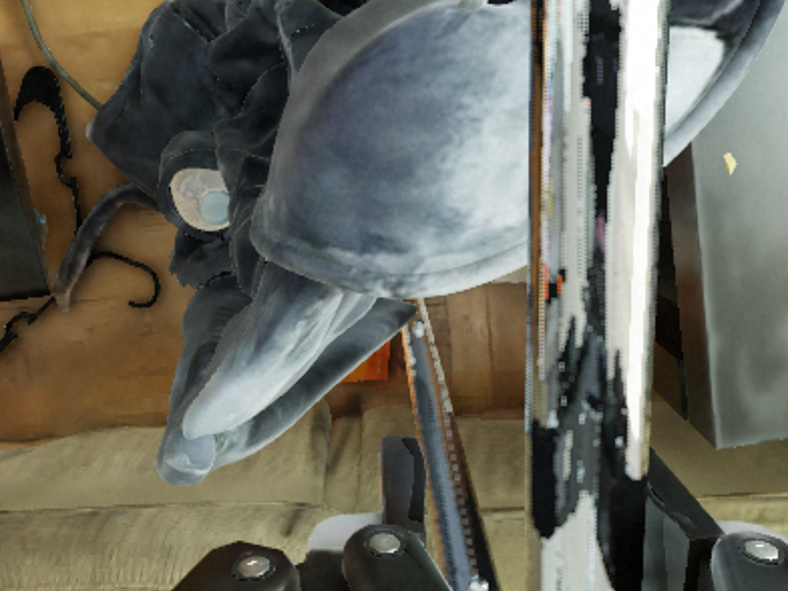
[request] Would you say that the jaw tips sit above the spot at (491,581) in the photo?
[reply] Yes.
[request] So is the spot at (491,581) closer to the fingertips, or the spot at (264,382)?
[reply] The spot at (264,382), it's closer.
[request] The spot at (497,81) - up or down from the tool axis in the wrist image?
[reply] That's a move up.
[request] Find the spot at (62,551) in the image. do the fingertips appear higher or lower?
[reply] In the image, the fingertips appear higher than the spot at (62,551).
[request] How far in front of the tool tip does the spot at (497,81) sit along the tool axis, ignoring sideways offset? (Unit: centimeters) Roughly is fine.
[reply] Estimated 6 cm.
